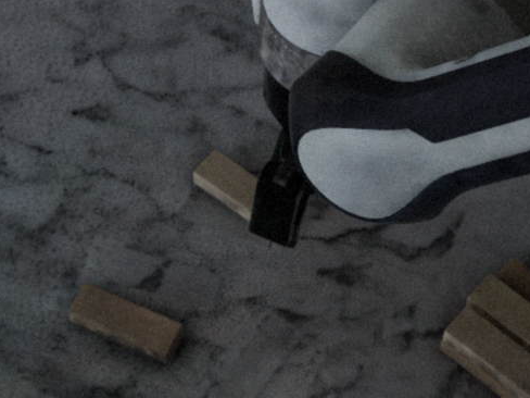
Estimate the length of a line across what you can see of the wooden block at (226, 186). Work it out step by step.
True span ≈ 2.8 cm
Endpoints: (218, 199), (241, 167)
Apparent span = √((241 − 218)² + (199 − 167)²) = 39 px
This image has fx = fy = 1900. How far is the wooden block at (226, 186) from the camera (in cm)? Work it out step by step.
Depth = focal length × true span / apparent span = 1900 × 2.8 / 39 = 136.4 cm
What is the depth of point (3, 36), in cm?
142.0
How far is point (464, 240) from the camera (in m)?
1.326
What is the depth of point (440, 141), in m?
0.904
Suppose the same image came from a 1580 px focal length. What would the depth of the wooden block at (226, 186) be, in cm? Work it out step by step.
Depth = focal length × true span / apparent span = 1580 × 2.8 / 39 = 113.4 cm
